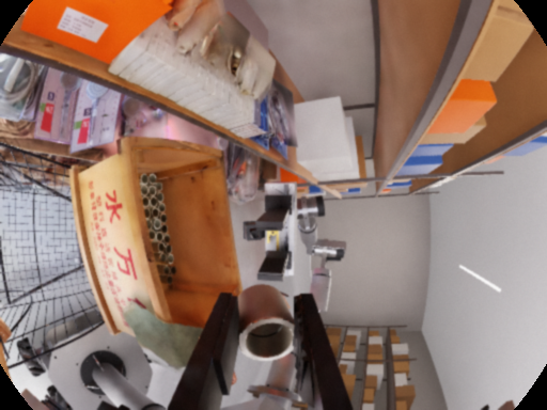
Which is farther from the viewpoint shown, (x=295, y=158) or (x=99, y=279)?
(x=295, y=158)

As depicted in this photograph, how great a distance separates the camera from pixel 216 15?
10.93 inches

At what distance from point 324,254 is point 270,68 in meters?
0.590

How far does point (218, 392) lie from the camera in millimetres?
62

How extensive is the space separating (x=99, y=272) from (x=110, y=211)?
17.0cm

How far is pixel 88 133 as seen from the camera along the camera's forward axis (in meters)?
0.467

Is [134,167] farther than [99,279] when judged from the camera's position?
No

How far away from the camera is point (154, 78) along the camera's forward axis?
0.813ft

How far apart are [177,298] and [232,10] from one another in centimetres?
77.4

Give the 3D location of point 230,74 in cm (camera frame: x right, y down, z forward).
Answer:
(-8.3, -25.1, 36.0)

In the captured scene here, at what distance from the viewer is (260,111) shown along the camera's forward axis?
1.551 ft

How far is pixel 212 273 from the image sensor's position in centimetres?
59.9

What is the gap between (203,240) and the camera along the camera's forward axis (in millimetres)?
594

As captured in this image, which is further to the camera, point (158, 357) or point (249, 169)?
point (249, 169)

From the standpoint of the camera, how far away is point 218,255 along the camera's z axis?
585 millimetres

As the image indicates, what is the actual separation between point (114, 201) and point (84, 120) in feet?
1.381

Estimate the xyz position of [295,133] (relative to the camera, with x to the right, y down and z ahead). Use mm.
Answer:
(83, -270, 794)
